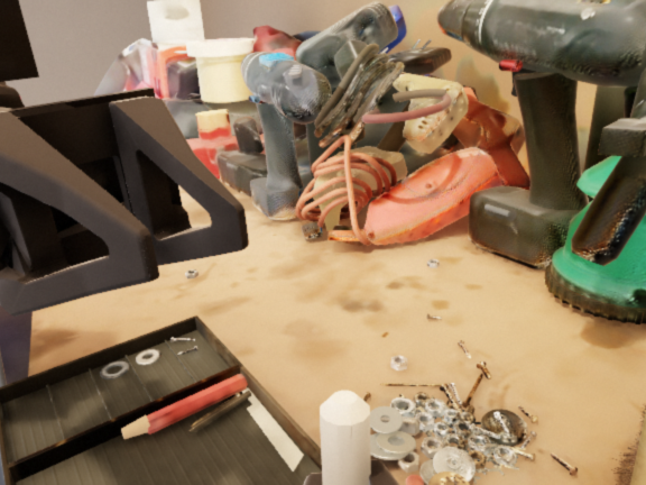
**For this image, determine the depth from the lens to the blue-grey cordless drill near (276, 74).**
Maybe 586 mm.

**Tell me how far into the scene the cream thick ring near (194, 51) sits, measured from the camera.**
I'd say 859 mm.

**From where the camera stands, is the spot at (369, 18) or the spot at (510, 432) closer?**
I'd say the spot at (510, 432).

